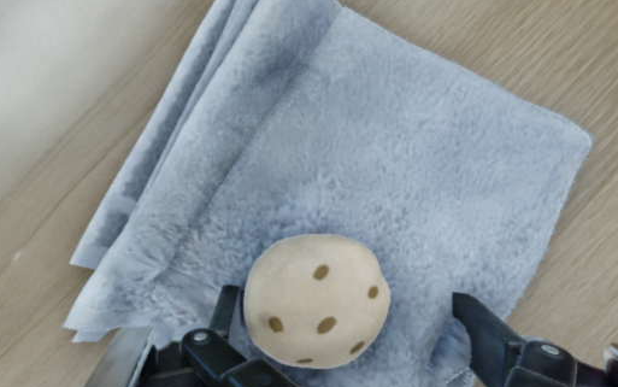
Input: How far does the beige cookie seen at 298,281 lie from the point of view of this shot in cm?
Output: about 11.3 centimeters
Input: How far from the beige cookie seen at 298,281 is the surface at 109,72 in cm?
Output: about 13.3 centimeters
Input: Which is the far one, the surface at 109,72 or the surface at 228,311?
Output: the surface at 109,72
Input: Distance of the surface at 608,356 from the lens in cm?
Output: about 11.2 centimeters
